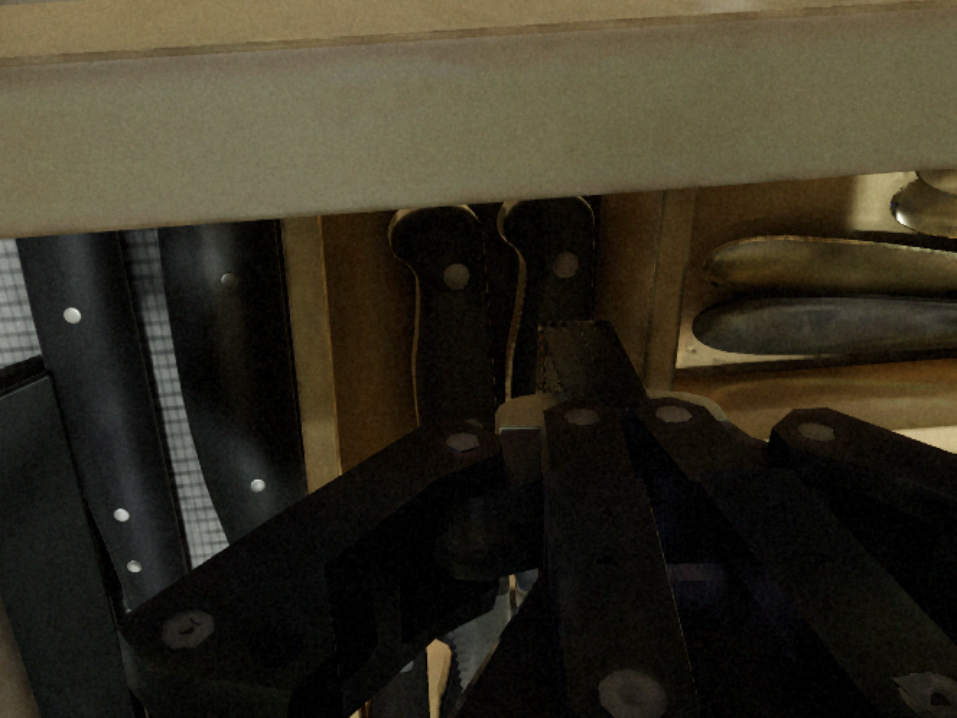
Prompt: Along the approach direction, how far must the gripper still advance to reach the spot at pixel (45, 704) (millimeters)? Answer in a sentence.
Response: The along-axis distance from the fingertips to the spot at pixel (45, 704) works out to 21 mm.

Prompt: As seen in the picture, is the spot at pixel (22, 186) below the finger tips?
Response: No.

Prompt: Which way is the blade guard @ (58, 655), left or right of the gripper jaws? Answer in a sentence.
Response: With the gripper as reference, the blade guard @ (58, 655) sits to the left.

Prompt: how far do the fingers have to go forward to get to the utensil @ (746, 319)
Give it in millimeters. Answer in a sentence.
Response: Moving straight along its axis, the tool tip reaches the level of the utensil @ (746, 319) after 31 mm.

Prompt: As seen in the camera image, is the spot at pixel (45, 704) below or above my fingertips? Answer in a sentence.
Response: The spot at pixel (45, 704) appears below the fingertips in the camera image.

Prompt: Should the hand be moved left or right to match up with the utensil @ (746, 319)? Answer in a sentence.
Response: Relative to the end effector, the utensil @ (746, 319) falls on the right.

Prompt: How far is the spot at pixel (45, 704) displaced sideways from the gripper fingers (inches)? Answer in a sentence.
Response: The lateral offset of the spot at pixel (45, 704) from the gripper fingertips is 5.3 in left.

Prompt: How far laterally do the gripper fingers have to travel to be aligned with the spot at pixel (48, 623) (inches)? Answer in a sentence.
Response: The TCP must translate sideways to align with the spot at pixel (48, 623), by 5.0 in left.

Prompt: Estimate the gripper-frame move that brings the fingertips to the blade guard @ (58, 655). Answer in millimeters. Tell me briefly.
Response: It's 128 mm left, 98 mm down and 22 mm forward.

